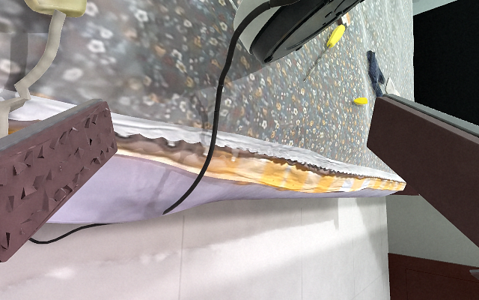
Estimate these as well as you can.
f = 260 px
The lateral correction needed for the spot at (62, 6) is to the left.
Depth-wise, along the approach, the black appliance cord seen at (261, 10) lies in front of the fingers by 15.2 cm.
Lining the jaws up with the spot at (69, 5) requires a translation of 12.0 cm left and 4.8 cm up.
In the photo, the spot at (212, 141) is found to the left of the gripper.
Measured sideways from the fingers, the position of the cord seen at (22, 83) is 15.4 cm left.
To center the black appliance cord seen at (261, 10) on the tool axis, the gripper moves 1.8 cm right and 4.7 cm up.
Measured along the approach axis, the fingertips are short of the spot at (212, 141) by 21.2 cm.
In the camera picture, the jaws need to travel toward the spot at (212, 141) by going down.
